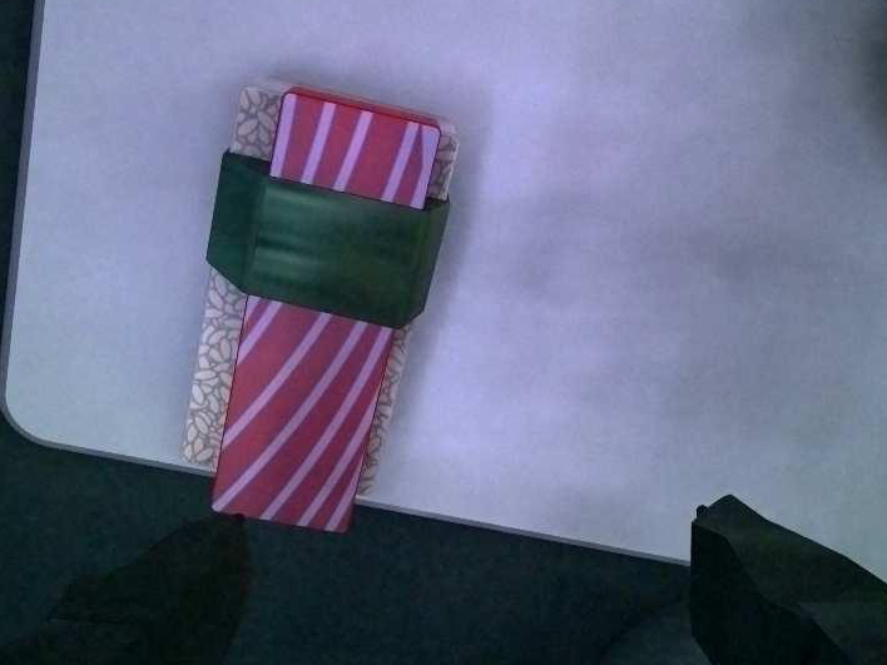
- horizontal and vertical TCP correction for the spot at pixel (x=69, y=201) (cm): 7.4 to the left, 1.7 up
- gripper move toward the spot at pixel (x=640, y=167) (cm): 3.7 to the right, 2.2 up, 7.5 forward
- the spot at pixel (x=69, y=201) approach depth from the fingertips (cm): 6.9
